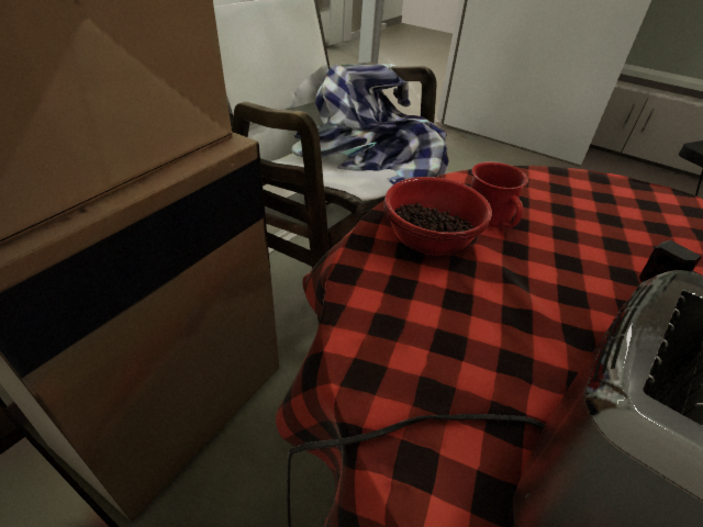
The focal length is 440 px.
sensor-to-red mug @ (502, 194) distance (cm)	71.1
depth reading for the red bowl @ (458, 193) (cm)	73.0
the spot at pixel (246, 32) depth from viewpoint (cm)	121.8
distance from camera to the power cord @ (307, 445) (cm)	42.9
